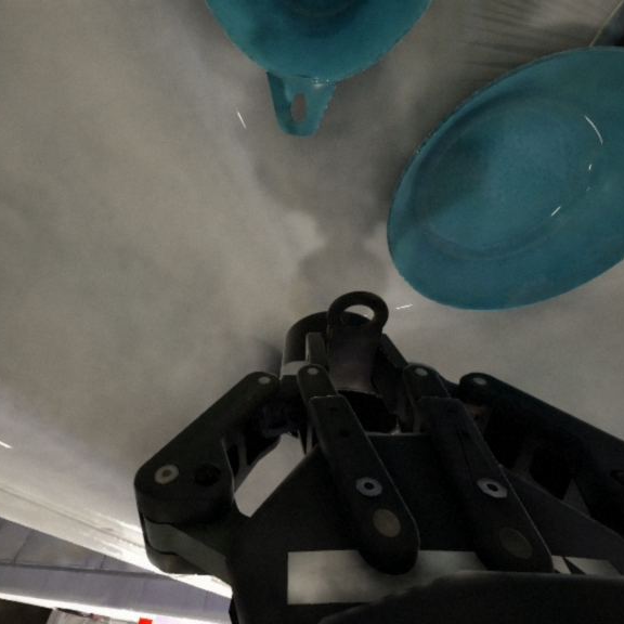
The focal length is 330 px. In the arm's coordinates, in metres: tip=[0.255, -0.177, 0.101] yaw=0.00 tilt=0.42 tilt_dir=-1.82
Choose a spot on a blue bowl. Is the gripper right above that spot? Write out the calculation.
Blue bowl: pixel (476, 235)
Spot straight below the gripper: (342, 234)
Offset right in the image ≈ 0.095 m
Offset up in the image ≈ 0.007 m
Image right, in the arm's axes = (cos(yaw), sin(yaw)) = (cos(0.00), sin(0.00)) = (1.000, 0.000)
Image up, in the arm's axes = (-sin(yaw), cos(yaw)) = (0.000, 1.000)
Move = offset right × image right + offset up × image up = 0.095 × (1.000, 0.000) + 0.007 × (0.000, 1.000) = (0.095, 0.007) m
Target = tip + move = (0.255, -0.177) + (0.095, 0.007) = (0.350, -0.170) m
Distance to move = √(0.095² + 0.007²) = 0.095 m
Lined up (within 0.02 m)? 0.095 ≥ 0.02, so no
